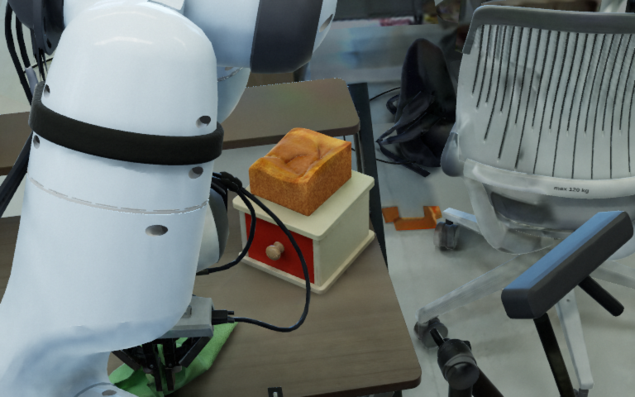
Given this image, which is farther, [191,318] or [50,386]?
[191,318]

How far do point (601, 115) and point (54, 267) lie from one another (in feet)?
4.86

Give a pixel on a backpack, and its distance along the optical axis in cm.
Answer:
[422,100], 274.8 cm

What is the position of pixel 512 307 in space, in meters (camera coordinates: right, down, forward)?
(0.173, 0.096, 0.912)

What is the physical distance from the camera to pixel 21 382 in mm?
625

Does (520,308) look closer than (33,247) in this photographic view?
No

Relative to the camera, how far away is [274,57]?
65.4cm

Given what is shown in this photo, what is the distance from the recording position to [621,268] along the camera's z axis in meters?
2.29

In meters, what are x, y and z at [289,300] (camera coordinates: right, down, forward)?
(-0.039, 0.142, 1.434)

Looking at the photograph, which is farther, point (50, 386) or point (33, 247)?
point (50, 386)

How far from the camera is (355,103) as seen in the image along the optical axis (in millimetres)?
1635

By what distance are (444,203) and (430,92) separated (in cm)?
31.8

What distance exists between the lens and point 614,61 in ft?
5.89

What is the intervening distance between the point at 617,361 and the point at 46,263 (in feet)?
6.21

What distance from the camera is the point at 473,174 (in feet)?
6.56

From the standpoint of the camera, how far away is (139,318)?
0.60 m

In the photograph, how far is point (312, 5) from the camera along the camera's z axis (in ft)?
2.09

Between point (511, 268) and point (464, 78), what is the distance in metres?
0.53
